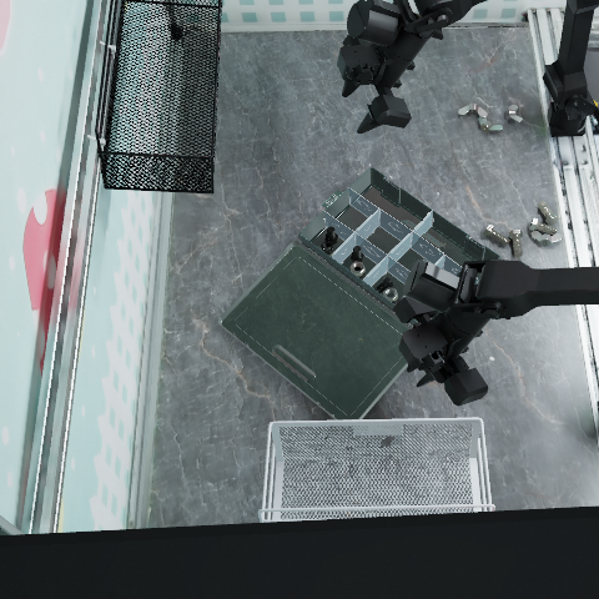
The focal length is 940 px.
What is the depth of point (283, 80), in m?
1.853
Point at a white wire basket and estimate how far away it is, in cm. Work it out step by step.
Position in the image: (394, 429)
Edges: (264, 472), (486, 461)
Apparent size = √((486 - 264)² + (472 - 461)²) = 222 px
Physical size ≈ 25.7 cm
Depth = focal length · physical size / apparent size = 940 · 25.7 / 222 = 108.8 cm
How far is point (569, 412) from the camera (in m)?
1.520
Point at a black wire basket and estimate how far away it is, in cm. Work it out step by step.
Position in the image: (104, 155)
Edges: (100, 92), (216, 97)
Apparent size = √((216 - 100)² + (97 - 92)²) = 116 px
Physical size ≈ 15.6 cm
Depth = focal length · physical size / apparent size = 940 · 15.6 / 116 = 126.4 cm
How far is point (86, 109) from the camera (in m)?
1.254
